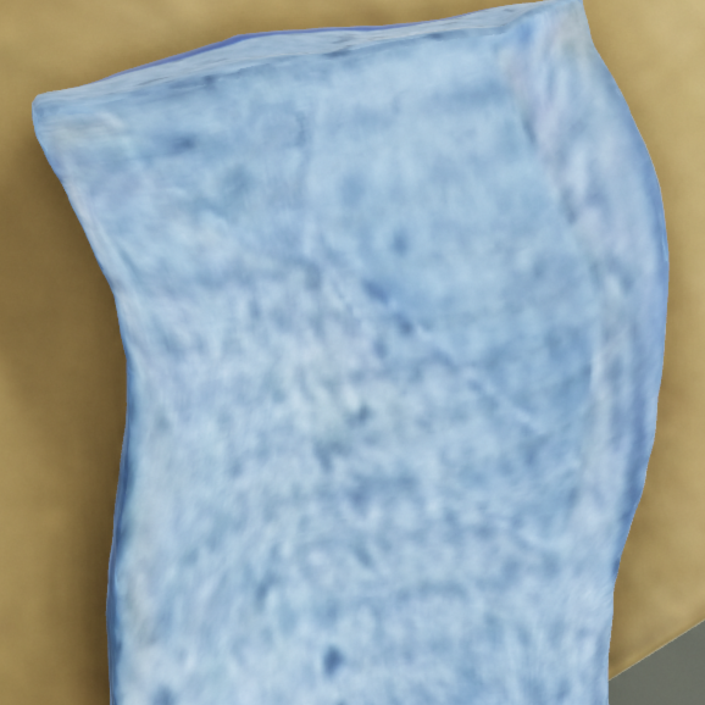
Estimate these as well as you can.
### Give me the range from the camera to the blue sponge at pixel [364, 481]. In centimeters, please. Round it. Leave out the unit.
17

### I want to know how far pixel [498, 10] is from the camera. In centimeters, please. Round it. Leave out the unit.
17

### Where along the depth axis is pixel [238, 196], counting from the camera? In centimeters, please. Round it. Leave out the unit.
16

